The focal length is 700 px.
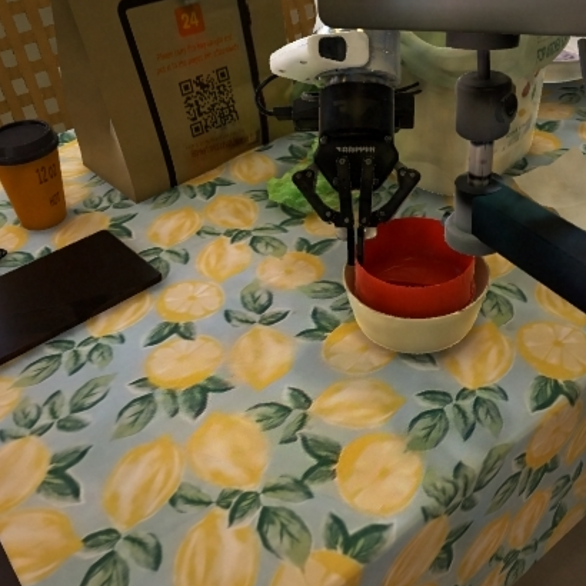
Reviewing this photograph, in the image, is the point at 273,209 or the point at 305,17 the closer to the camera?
the point at 273,209

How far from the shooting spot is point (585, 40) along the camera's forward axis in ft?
0.86

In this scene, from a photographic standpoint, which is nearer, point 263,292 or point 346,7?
point 346,7

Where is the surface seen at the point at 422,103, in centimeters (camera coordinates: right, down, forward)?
(15.7, -23.0, 83.3)

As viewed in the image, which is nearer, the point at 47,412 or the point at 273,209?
the point at 47,412

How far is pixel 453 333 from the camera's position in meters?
0.67

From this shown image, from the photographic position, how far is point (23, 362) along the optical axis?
74.0cm

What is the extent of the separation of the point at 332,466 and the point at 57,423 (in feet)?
0.87

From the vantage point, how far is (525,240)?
0.33 metres

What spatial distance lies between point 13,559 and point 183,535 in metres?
0.13

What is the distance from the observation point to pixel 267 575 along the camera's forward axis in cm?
53.2

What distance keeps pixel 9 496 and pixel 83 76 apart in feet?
1.90

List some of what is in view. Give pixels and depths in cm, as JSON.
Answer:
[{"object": "orange coffee cup", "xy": [43, 205], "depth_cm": 91.3}, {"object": "dark tablet", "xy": [17, 315], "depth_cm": 78.9}, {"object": "beige bowl", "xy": [419, 335], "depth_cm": 65.5}]

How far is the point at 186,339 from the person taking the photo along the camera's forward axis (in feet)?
2.44

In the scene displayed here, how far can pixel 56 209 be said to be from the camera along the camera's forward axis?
3.052 ft

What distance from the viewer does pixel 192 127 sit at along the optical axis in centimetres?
97.2

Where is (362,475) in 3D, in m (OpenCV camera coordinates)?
(0.059, 0.154, 0.592)

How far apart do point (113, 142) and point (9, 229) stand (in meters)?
0.18
